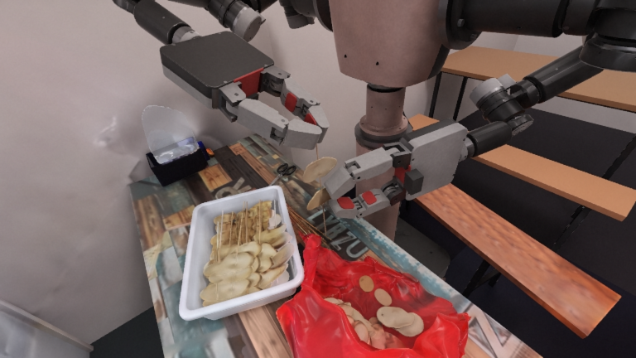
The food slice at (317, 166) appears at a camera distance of 42.8 cm.
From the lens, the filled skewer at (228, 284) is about 54.4 cm away.
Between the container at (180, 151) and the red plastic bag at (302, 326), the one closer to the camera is the red plastic bag.
